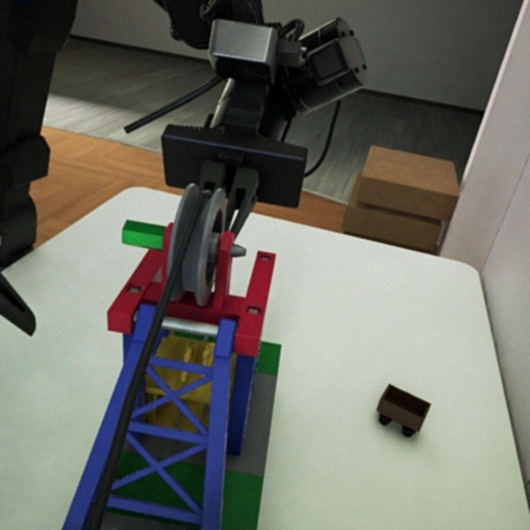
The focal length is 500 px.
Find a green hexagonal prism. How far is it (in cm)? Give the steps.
Pixel: (143, 233)
Endpoints: (121, 231), (163, 238)
Apparent size = sqrt((163 - 121)**2 + (238 - 231)**2) = 43 px
True size ~ 2.4 cm
Depth = focal length * true size / apparent size = 500 * 2.4 / 43 = 27.9 cm
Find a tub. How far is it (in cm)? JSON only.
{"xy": [401, 406], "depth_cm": 47.8}
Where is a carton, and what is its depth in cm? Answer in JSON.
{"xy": [401, 180], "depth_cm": 155.8}
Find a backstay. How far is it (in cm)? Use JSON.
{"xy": [222, 358], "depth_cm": 28.4}
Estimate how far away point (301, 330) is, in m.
0.588
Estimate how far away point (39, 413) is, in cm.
43.7
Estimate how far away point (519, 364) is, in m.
0.527
